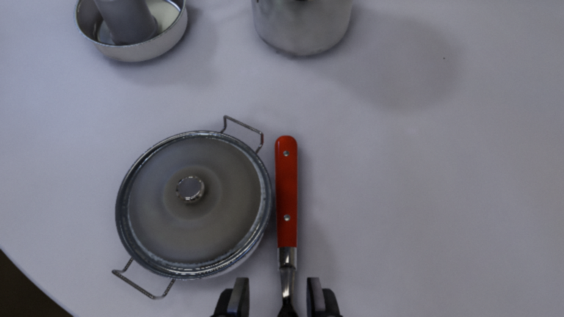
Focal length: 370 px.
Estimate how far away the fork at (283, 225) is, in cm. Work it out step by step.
True size ≈ 1.5 cm
Endpoints: (276, 226), (297, 225)
Apparent size = √((297 - 276)² + (226 - 225)²) = 21 px
Depth = focal length × true size / apparent size = 370 × 1.5 / 21 = 26.4 cm
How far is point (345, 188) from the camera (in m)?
0.28
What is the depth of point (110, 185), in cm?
28.3
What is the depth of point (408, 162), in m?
0.29
